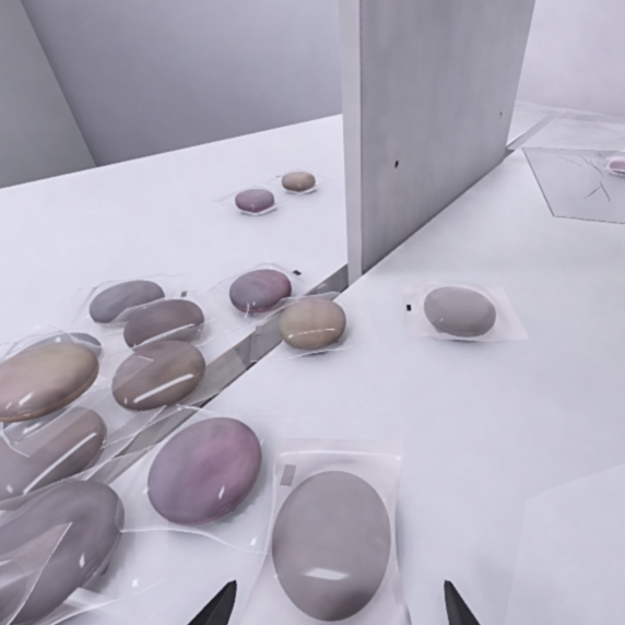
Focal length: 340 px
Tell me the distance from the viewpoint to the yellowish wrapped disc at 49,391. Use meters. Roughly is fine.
Roughly 0.18 meters.
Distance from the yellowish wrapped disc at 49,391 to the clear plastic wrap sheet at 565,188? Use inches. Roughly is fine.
Roughly 23 inches.
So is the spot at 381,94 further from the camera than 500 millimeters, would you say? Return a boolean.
False
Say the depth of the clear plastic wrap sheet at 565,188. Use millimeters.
Roughly 421 millimeters.
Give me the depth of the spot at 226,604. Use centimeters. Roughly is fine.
Roughly 11 centimeters.
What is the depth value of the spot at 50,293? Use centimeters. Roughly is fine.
Roughly 31 centimeters.
